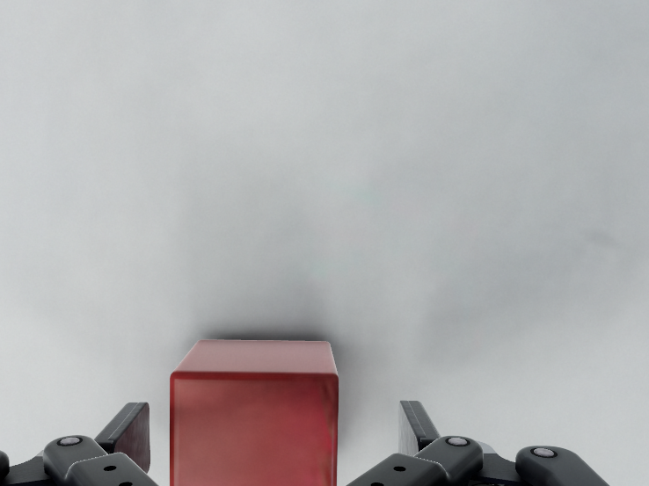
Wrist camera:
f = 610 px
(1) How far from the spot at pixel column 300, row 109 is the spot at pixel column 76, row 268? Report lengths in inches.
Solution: 4.0 inches
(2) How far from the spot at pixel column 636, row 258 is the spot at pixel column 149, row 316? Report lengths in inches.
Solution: 7.2 inches
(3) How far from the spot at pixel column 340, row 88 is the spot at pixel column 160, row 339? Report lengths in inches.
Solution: 4.5 inches
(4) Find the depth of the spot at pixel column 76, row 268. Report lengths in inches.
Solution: 8.6 inches
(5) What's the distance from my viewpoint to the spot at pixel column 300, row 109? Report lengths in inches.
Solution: 8.7 inches
